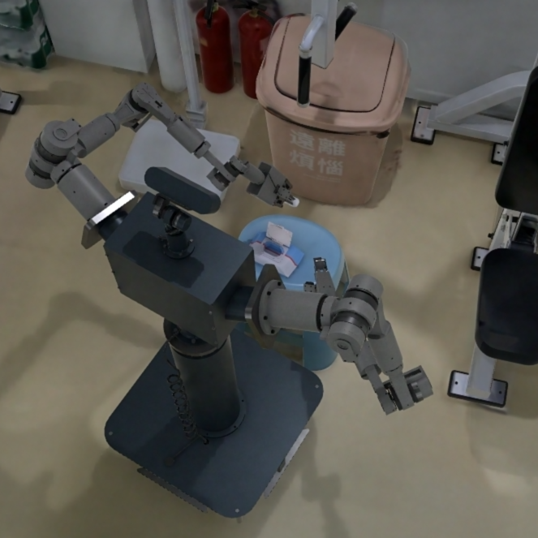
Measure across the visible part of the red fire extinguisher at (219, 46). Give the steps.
True size ~ 12.8 cm
Edge pixels: (198, 48), (231, 45)
Size in pixels = sqrt((231 - 198)**2 + (48 - 45)**2) = 33 px
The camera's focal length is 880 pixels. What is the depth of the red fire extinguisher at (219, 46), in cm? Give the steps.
Depth = focal length * true size / size in pixels = 880 * 12.8 / 33 = 341.3 cm
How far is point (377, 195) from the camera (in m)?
3.394
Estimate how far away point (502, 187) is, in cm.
250.5
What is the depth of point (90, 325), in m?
3.106
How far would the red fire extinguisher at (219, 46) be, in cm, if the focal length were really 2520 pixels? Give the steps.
Depth = focal length * true size / size in pixels = 2520 * 12.8 / 33 = 977.5 cm
